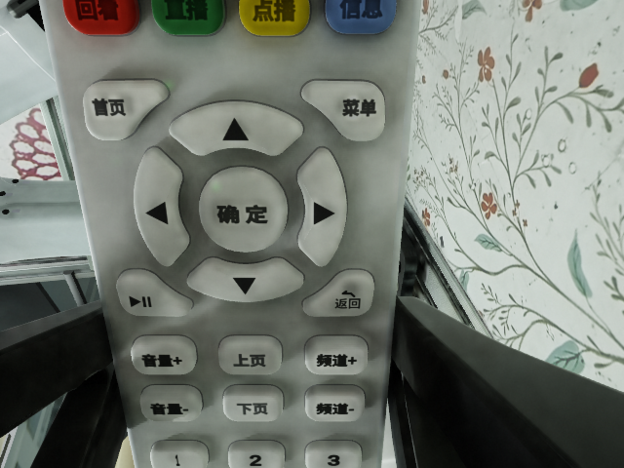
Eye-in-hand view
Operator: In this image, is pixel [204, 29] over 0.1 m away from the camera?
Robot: Nope.
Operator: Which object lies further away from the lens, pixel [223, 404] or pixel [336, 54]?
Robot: pixel [223, 404]
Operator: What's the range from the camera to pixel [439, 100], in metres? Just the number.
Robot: 0.331
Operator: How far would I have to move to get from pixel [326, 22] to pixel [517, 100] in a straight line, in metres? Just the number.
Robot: 0.212
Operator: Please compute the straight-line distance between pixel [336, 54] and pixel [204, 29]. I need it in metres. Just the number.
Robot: 0.017
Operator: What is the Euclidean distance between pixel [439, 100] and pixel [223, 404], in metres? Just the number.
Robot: 0.293
